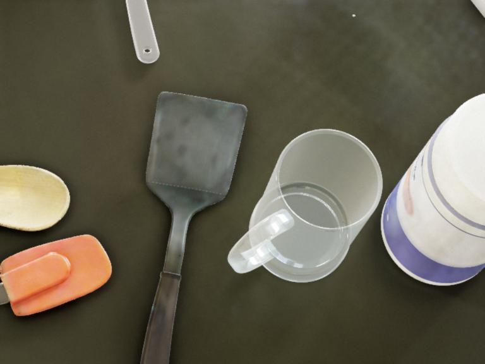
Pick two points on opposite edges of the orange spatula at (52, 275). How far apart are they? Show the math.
Actual span ≈ 5.8 cm
Edges: (42, 244), (62, 303)
Span in pixels = sqrt((62 - 42)^2 + (303 - 244)^2) = 62 px
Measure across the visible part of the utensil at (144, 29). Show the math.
Actual span ≈ 2.2 cm
Edges: (131, 33), (153, 27)
Span in pixels = sqrt((153 - 131)^2 + (33 - 27)^2) = 23 px
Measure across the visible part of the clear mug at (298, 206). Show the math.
Actual span ≈ 8.5 cm
Edges: (265, 189), (356, 236)
Span in pixels = sqrt((356 - 265)^2 + (236 - 189)^2) = 102 px
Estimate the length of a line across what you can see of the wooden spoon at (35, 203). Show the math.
Actual span ≈ 6.0 cm
Edges: (35, 166), (35, 230)
Span in pixels = 230 - 166 = 64 px
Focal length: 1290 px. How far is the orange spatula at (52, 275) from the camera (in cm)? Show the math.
Distance from the camera = focal length * actual span / span in pixels = 1290 * 5.8 / 62 = 120.7 cm
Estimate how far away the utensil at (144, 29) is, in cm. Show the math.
Distance from the camera = focal length * actual span / span in pixels = 1290 * 2.2 / 23 = 123.4 cm
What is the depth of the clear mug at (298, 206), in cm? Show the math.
Distance from the camera = focal length * actual span / span in pixels = 1290 * 8.5 / 102 = 107.5 cm
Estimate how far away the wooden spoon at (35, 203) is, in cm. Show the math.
Distance from the camera = focal length * actual span / span in pixels = 1290 * 6.0 / 64 = 120.9 cm
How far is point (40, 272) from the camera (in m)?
1.139
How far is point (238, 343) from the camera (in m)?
1.154
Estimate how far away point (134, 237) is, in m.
1.174
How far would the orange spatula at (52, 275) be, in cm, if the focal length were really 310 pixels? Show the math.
Distance from the camera = focal length * actual span / span in pixels = 310 * 5.8 / 62 = 29.0 cm
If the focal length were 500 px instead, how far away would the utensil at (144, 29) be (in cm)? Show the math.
Distance from the camera = focal length * actual span / span in pixels = 500 * 2.2 / 23 = 47.8 cm
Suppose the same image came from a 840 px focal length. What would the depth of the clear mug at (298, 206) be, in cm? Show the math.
Distance from the camera = focal length * actual span / span in pixels = 840 * 8.5 / 102 = 70.0 cm
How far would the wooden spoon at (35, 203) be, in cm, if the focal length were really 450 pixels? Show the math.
Distance from the camera = focal length * actual span / span in pixels = 450 * 6.0 / 64 = 42.2 cm
